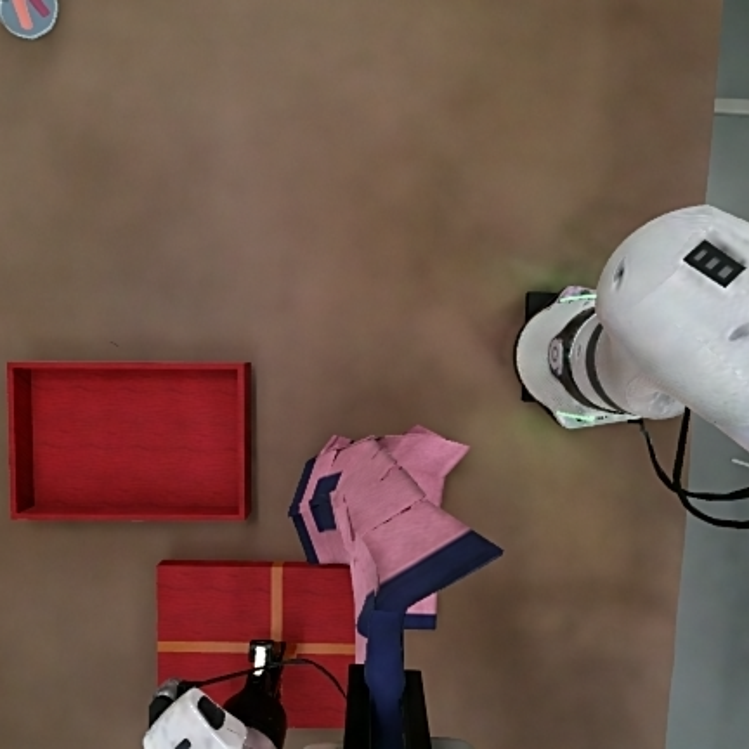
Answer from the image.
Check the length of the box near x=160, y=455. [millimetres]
321
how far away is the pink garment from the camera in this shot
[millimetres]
355
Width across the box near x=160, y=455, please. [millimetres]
208
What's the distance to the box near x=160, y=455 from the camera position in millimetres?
695
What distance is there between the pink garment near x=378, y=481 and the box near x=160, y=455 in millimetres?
452
